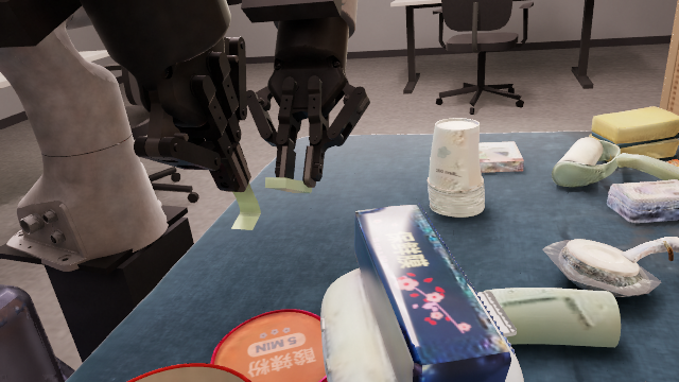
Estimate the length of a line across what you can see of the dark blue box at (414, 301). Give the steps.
True span ≈ 6.0 cm
Edges: (374, 315), (466, 284)
Span in the image = √((466 - 374)² + (315 - 284)²) = 97 px
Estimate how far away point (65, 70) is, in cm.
57.6
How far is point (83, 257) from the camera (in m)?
0.653
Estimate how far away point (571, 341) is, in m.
0.434
